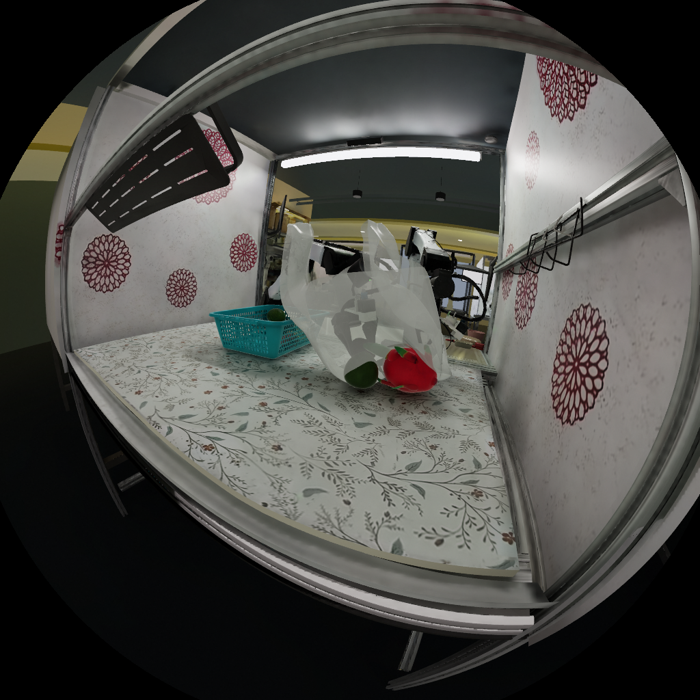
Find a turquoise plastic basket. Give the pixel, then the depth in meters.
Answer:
[271, 350], 0.656 meters

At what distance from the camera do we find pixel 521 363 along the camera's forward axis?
20.99 inches

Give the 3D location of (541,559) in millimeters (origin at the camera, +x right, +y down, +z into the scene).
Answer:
(223, 245, 177)

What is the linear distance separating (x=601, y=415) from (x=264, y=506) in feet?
1.21

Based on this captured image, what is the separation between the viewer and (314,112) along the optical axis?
785mm

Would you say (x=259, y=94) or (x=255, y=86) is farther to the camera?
(x=259, y=94)

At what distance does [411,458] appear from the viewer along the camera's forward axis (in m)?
0.33

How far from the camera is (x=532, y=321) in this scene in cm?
49.2

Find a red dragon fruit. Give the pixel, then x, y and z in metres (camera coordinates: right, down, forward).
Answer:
(420, 377), at (0.137, 0.054, 0.498)

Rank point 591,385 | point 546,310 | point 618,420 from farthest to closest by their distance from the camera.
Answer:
point 546,310 → point 591,385 → point 618,420

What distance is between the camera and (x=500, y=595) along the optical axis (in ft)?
0.42

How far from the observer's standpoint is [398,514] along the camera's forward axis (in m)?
0.23

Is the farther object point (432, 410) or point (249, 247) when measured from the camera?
point (249, 247)

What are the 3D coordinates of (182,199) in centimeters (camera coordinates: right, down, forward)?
(-23.9, -21.4, 27.6)

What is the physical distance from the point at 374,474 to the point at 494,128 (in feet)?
4.12

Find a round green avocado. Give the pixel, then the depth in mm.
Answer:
[370,374], 518 mm

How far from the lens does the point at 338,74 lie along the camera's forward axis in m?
0.54

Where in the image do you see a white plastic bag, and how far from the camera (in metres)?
(359,305), 0.435 metres

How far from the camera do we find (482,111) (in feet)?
1.96

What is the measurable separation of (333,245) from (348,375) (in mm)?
395

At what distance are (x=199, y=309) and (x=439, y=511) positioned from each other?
1.21m
